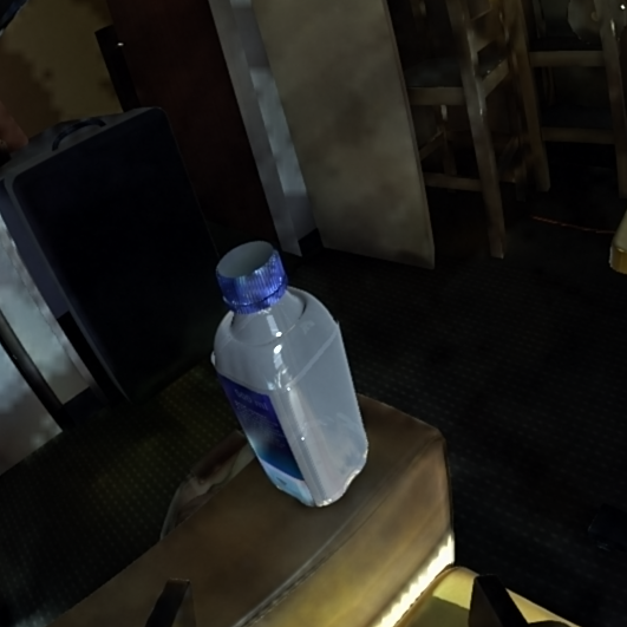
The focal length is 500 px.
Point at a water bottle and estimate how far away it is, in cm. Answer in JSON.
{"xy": [279, 368], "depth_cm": 23.4}
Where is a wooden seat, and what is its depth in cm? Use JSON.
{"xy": [444, 74], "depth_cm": 157.7}
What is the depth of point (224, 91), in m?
1.81
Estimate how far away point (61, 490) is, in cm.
120.0
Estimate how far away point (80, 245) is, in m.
1.13
